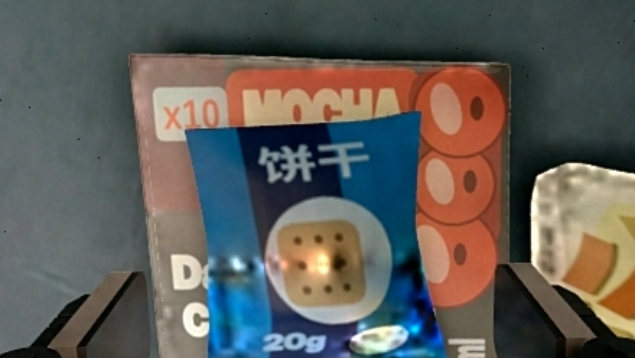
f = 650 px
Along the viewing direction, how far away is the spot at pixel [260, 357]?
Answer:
8.1 in
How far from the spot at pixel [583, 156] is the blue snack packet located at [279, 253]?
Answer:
4.3 in
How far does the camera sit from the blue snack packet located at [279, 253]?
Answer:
7.6 in
